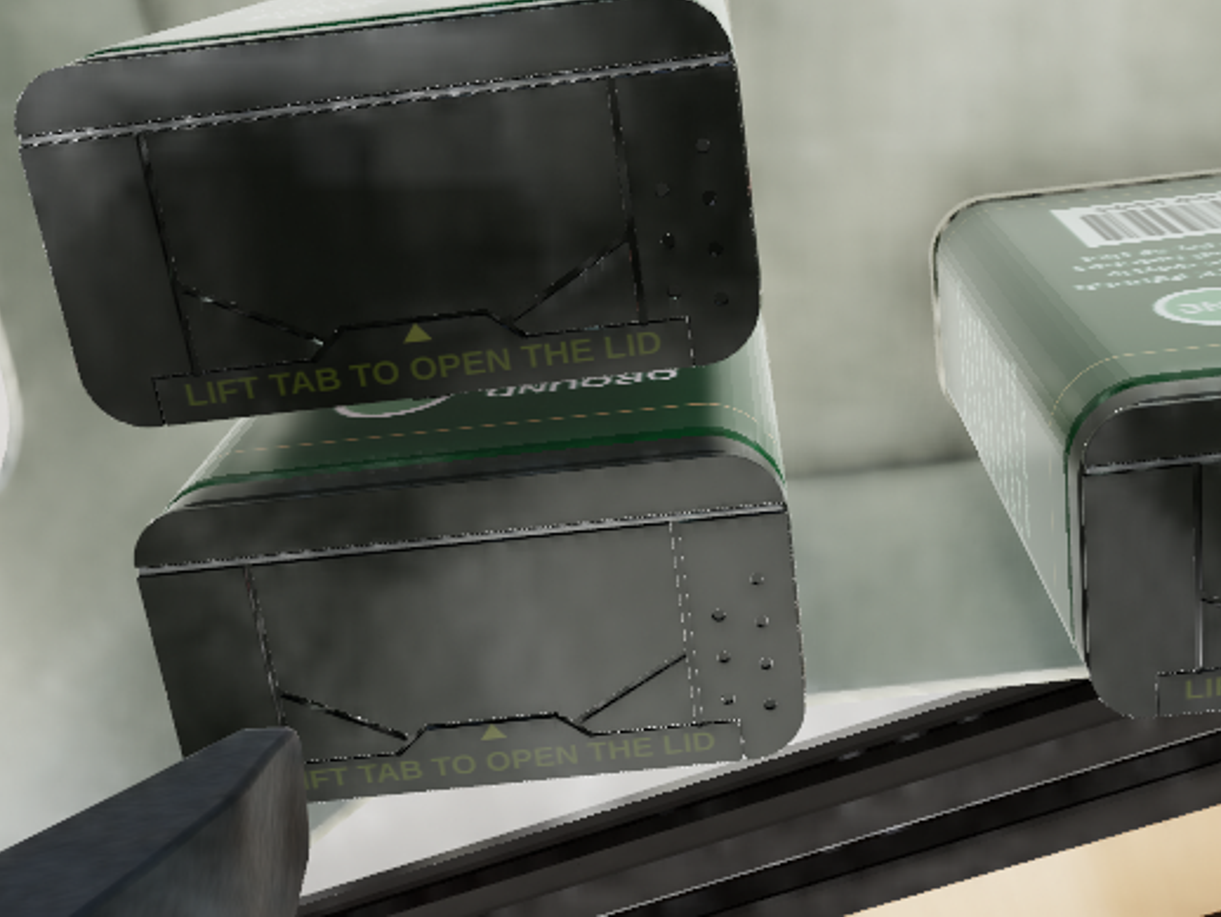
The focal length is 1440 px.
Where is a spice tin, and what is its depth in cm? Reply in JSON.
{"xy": [602, 100], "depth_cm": 11.4}
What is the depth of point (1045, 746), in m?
0.21
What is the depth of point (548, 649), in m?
0.13
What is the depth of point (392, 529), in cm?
12.5
